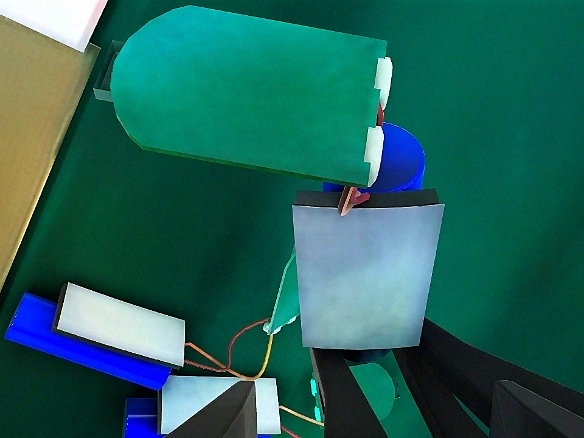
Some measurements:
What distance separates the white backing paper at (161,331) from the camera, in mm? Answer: 309 mm
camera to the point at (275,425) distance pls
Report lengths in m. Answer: 0.327 m
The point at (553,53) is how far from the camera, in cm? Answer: 31.7 cm
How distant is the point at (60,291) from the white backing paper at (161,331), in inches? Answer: 1.8 in
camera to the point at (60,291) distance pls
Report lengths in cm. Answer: 30.2 cm
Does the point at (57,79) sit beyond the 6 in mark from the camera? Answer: yes
